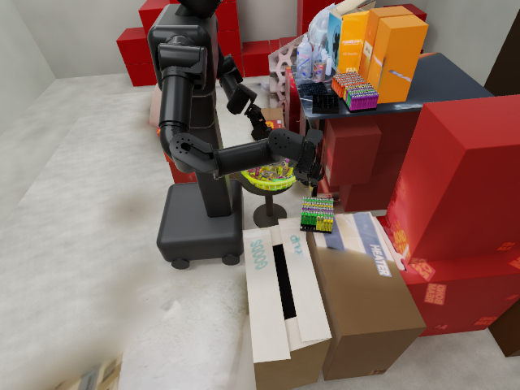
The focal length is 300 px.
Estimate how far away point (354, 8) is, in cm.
160.1
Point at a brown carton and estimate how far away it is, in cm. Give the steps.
Location: (296, 304)
Edges: (248, 307), (322, 301)
Apparent size = sqrt((322 - 248)^2 + (307 - 301)^2) = 74 px
Physical size: about 24.8 cm
Distance from the camera = focal length * physical size / apparent size = 300 * 24.8 / 74 = 100.5 cm
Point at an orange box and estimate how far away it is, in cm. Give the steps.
Location: (396, 50)
Edges: (373, 52), (416, 65)
Apparent size = sqrt((416 - 373)^2 + (65 - 52)^2) = 45 px
Physical size: about 20.0 cm
Distance from the camera = focal length * physical size / apparent size = 300 * 20.0 / 45 = 133.3 cm
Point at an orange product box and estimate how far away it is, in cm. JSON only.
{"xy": [374, 19], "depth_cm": 134.6}
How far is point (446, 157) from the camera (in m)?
0.787
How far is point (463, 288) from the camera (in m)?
1.072
